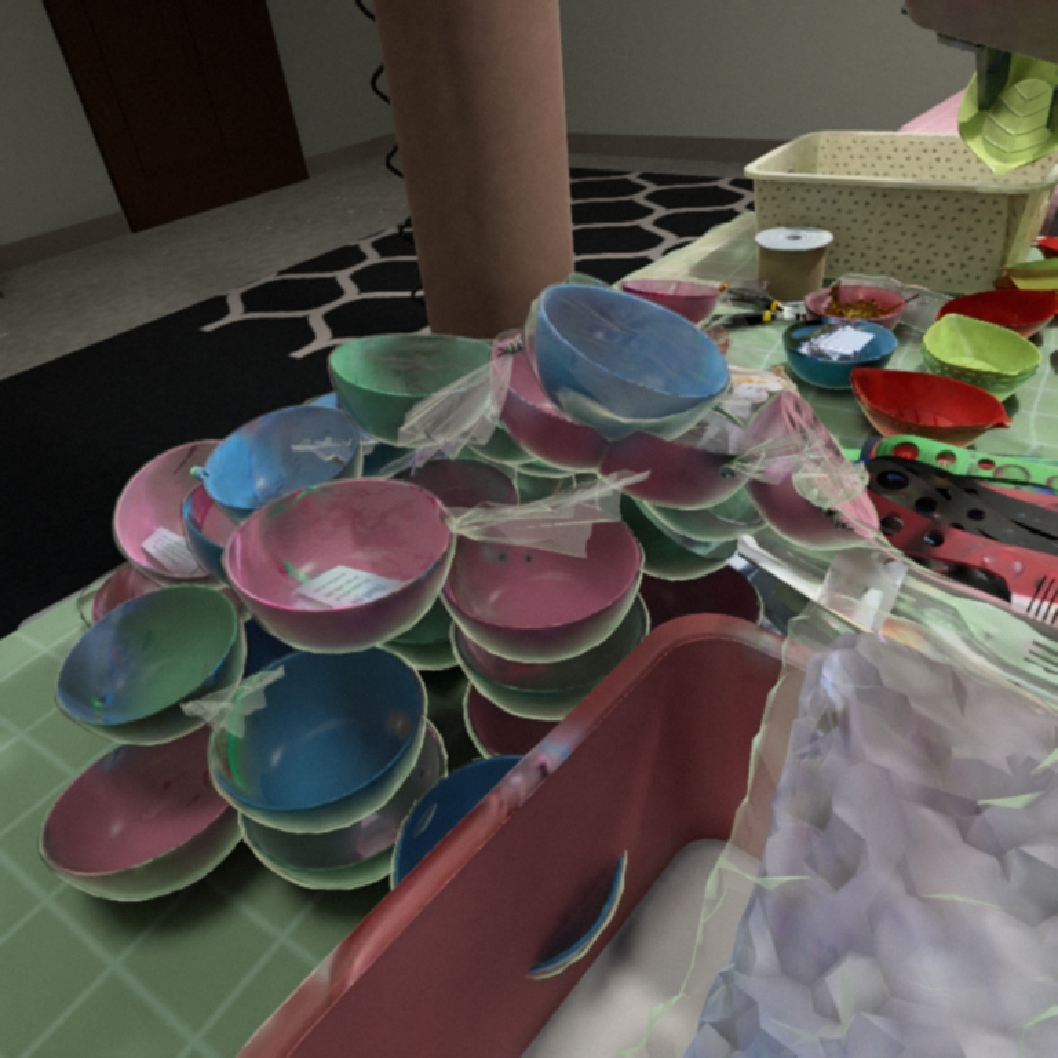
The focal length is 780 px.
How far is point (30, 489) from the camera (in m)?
1.386
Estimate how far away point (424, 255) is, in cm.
84.5
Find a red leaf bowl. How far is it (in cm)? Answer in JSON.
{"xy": [904, 389], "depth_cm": 56.6}
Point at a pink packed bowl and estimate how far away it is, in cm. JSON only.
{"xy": [305, 551], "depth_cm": 28.4}
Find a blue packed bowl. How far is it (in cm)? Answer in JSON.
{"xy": [612, 339], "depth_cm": 30.3}
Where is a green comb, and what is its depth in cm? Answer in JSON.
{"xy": [931, 451], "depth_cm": 48.4}
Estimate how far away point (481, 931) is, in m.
0.231
